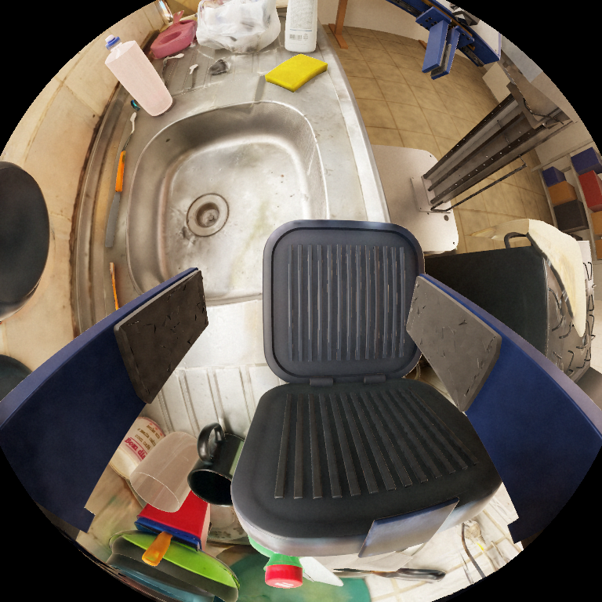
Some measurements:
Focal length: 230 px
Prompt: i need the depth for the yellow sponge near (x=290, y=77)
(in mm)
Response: 280

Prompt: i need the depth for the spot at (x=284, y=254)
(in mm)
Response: 277

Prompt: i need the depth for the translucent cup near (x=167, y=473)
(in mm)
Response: 201

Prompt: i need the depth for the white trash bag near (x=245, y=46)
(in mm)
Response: 264

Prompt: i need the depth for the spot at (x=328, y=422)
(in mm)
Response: 189

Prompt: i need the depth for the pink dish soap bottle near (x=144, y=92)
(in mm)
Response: 219

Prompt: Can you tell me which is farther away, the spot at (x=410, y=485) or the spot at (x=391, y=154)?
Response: spot at (x=391, y=154)

